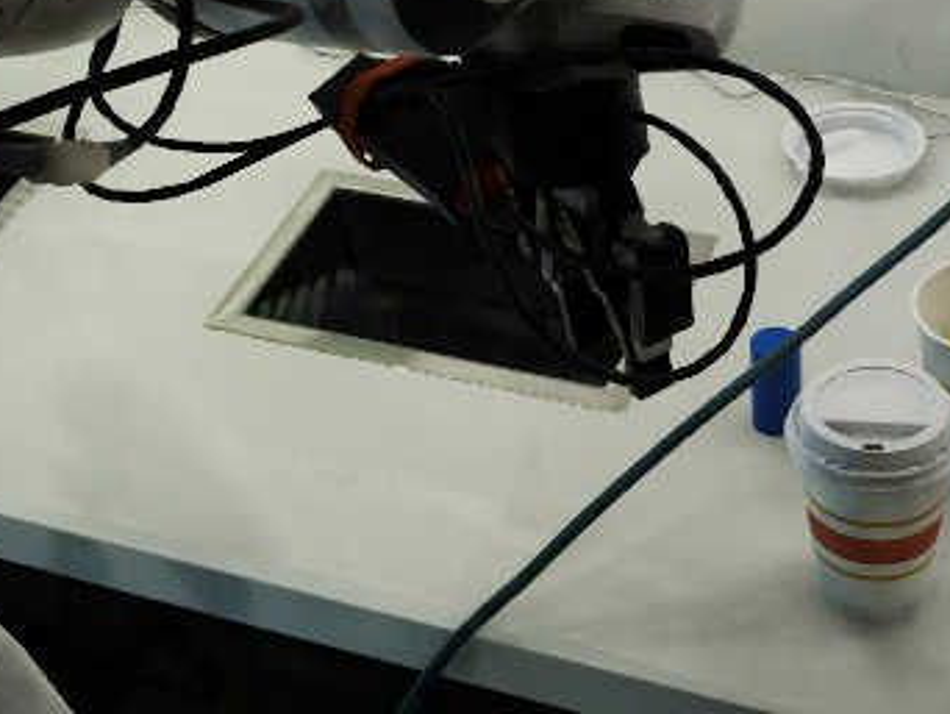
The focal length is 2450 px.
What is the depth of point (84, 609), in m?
1.505
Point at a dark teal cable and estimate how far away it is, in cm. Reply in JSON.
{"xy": [690, 423], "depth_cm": 134.2}
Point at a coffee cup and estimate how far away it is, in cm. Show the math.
Location: (898, 532)
Edges: (811, 544), (936, 546)
Size in the image = sqrt((936 - 811)**2 + (546 - 544)**2) = 125 px
Actual size ~ 6.4 cm
Distance from the camera = focal length * actual size / size in the image = 2450 * 6.4 / 125 = 125.4 cm
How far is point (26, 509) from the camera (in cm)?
148.8
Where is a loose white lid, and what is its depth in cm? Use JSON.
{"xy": [893, 145], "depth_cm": 167.4}
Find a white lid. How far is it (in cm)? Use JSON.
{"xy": [901, 404], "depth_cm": 127.2}
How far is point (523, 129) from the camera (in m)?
1.121
